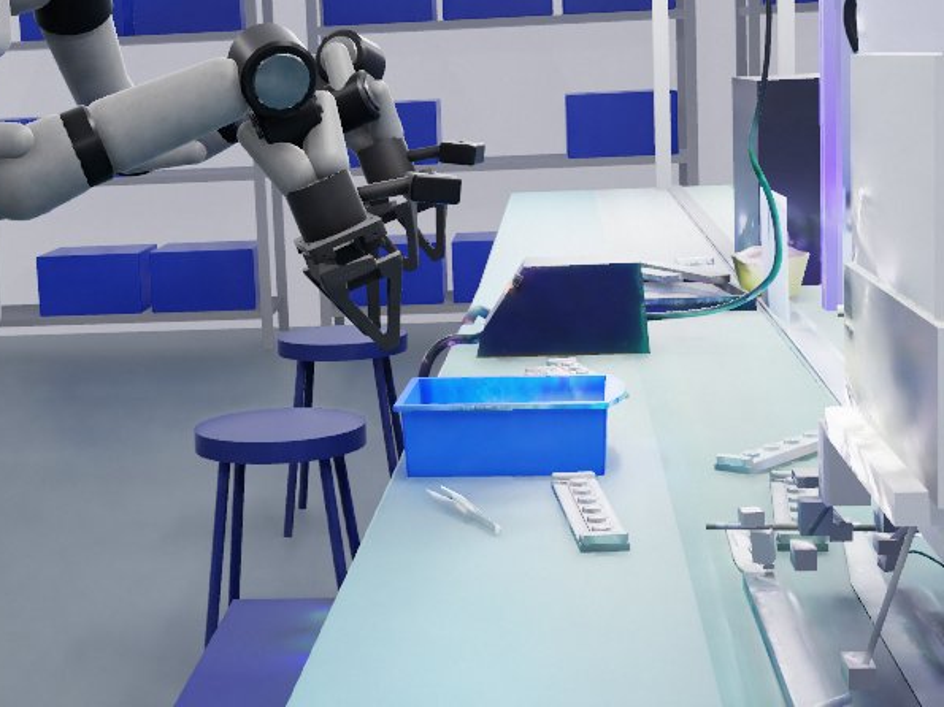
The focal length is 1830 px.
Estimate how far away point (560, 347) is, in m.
2.364
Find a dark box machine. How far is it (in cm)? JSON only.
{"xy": [559, 289], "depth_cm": 235.3}
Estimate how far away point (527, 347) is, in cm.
237.0
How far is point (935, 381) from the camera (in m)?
0.894
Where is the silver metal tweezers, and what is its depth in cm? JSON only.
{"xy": [464, 506], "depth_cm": 155.7}
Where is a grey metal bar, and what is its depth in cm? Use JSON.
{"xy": [736, 465], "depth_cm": 167.4}
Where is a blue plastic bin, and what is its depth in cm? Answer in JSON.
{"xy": [494, 412], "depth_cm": 169.5}
